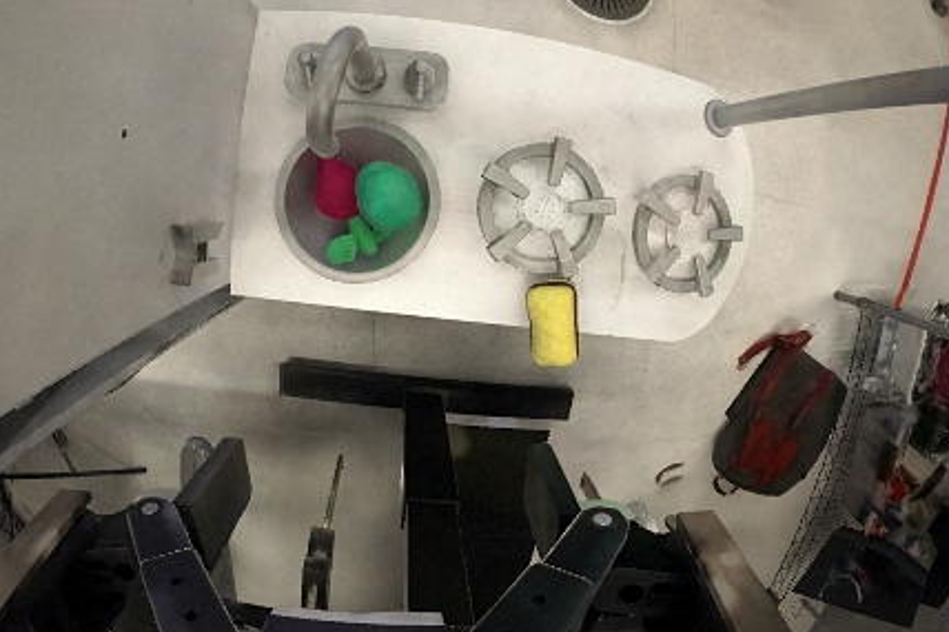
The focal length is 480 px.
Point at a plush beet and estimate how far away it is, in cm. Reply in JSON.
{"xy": [335, 185], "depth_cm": 45.9}
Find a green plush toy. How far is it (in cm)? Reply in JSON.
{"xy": [380, 182], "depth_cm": 43.2}
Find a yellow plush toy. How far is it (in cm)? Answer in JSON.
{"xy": [544, 307], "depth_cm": 44.0}
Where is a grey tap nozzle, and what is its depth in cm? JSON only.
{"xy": [333, 74], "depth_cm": 27.9}
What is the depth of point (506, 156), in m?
0.44
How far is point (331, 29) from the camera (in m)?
0.42
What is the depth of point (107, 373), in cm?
26.3
